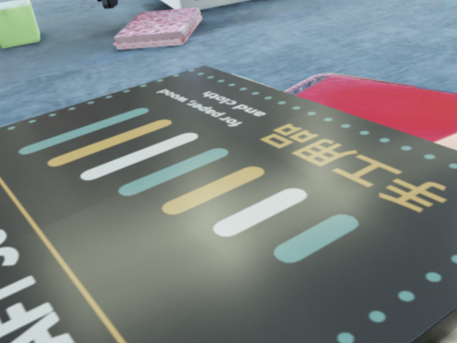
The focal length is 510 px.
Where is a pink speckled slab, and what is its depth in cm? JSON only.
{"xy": [157, 42], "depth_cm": 42.5}
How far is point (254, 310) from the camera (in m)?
0.113
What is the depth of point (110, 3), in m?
0.444
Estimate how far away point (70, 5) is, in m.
0.633
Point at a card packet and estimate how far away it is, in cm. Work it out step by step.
Pixel: (170, 23)
Edge pixels: (122, 29), (194, 22)
Size in the image = √((194 − 122)² + (29 − 22)²) = 72 px
Real size ≈ 6.4 cm
Distance from the camera = focal length × real size / size in the image = 510 × 6.4 / 72 = 45.3 cm
